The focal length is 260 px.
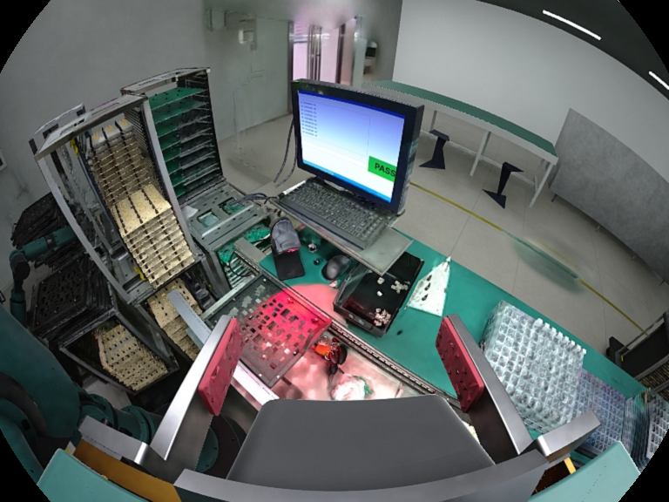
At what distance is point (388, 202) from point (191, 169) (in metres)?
0.933

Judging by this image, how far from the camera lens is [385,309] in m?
0.695

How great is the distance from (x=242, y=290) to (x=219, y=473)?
754mm

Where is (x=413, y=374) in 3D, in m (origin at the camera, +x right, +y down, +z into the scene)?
(0.196, 0.306, 0.578)

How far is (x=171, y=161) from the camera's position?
98.8 cm

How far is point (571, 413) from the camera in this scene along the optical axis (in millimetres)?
384

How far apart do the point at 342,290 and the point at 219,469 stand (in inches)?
34.15

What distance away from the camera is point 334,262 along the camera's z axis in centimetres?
76.8

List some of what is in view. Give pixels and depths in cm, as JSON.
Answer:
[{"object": "scanner", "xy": [287, 267], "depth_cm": 77.5}, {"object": "metal conveyor rails", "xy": [246, 248], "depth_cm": 83.7}, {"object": "board rack", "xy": [130, 279], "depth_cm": 72.7}, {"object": "dark grey carrier tray", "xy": [263, 376], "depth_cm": 55.2}, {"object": "cream circuit board", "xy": [145, 213], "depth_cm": 60.1}]

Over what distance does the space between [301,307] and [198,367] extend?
0.640 m

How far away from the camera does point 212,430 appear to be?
782mm

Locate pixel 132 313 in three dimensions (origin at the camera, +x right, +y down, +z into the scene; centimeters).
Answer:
(-86.7, 26.8, 86.6)

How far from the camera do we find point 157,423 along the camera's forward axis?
0.493 m

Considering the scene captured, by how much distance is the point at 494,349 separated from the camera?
0.549 metres

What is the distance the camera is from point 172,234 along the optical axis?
2.252 feet

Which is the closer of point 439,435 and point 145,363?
point 439,435

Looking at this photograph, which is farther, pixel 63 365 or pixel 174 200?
pixel 63 365
